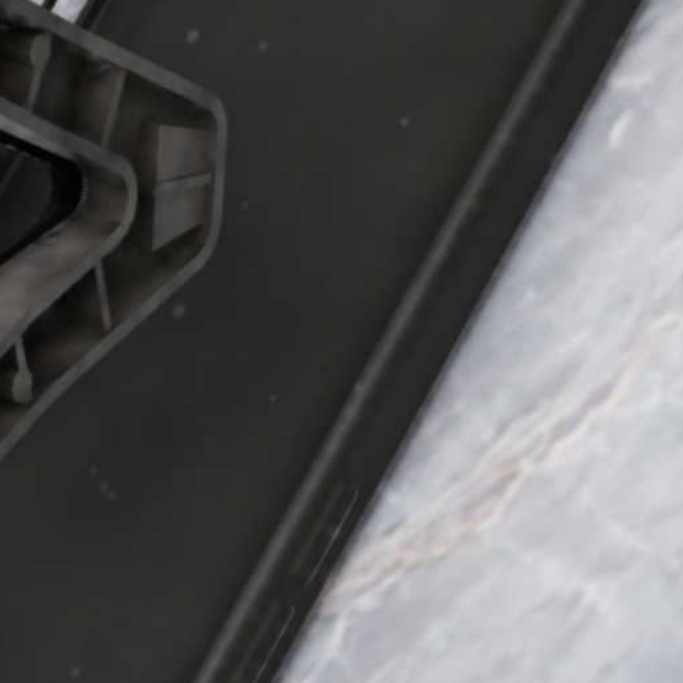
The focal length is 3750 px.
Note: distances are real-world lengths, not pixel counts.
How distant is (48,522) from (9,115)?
0.319 feet

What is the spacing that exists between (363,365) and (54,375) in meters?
0.063

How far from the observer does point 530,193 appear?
1.311ft

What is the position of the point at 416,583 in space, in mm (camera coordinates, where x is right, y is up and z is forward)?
(8, -25, 390)

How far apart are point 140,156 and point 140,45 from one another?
0.087 meters

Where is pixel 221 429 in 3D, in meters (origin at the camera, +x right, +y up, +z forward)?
(-0.013, -0.010, 0.411)

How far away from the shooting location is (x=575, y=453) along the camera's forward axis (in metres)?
0.386

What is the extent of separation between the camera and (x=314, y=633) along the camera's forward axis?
395 millimetres

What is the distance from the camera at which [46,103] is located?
346 millimetres

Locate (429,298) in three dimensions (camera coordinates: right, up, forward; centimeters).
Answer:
(0.9, 0.5, 39.3)

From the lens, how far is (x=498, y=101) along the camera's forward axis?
40.9 cm

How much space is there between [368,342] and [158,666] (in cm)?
4.1

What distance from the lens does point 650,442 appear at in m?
0.382

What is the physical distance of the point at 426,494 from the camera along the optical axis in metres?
0.395

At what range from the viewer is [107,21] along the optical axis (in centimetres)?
44.7

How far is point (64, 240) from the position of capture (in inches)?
13.78

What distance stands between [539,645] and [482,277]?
0.139 feet

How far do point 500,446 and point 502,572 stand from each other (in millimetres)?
14
